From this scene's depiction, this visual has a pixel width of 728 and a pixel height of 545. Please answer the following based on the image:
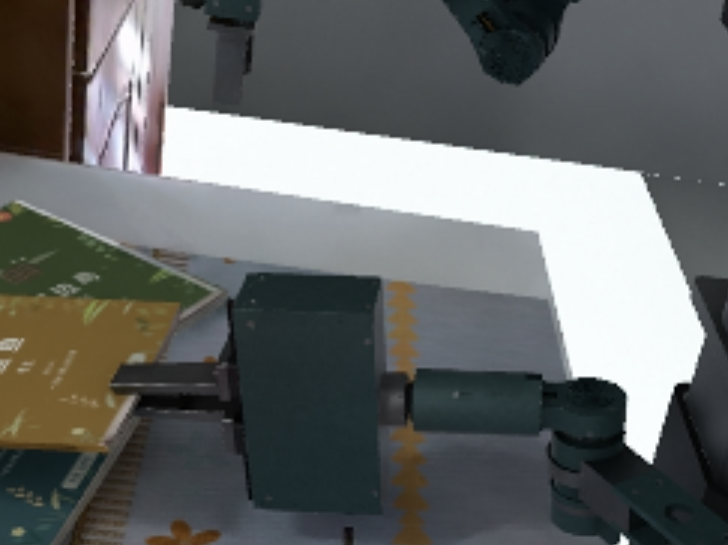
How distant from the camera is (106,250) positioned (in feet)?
3.894

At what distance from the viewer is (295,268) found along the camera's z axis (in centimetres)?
123.0

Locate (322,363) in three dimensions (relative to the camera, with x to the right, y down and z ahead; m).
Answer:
(-0.024, 0.054, 0.808)

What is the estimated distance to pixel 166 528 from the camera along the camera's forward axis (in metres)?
0.896

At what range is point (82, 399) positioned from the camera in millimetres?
852

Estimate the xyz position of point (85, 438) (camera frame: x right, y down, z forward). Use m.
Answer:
(-0.163, 0.098, 0.815)

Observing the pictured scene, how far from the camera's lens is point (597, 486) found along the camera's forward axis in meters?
0.804

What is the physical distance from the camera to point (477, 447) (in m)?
1.021

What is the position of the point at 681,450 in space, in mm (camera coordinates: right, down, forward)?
(222, 125, 928)

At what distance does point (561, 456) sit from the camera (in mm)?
823

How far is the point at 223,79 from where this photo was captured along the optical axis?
3.876 ft

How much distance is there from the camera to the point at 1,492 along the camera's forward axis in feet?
2.898
